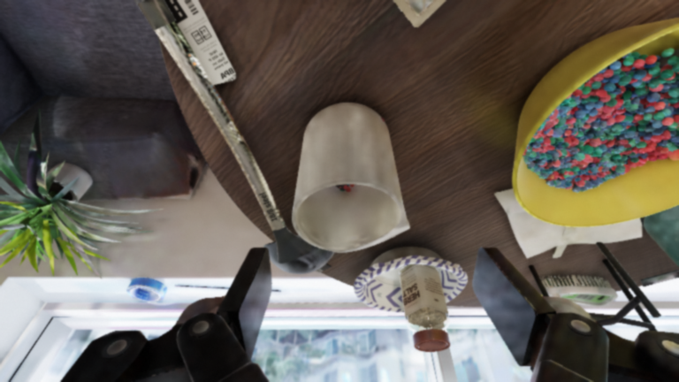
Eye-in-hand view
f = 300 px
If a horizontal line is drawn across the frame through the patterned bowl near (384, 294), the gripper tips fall above it.
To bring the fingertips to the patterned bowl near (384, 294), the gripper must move 0.054 m right, 0.239 m down and 0.252 m forward.
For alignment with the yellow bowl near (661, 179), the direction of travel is right.
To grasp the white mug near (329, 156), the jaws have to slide left.
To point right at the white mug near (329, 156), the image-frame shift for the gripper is up.
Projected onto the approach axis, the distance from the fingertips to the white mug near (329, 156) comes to 0.080 m.
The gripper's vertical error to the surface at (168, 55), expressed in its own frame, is 0.087 m up.
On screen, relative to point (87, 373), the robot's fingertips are higher.
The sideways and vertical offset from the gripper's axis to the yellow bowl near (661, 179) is 0.261 m right and 0.010 m down.
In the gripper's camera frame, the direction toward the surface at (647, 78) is up.
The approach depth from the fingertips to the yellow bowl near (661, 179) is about 0.125 m.
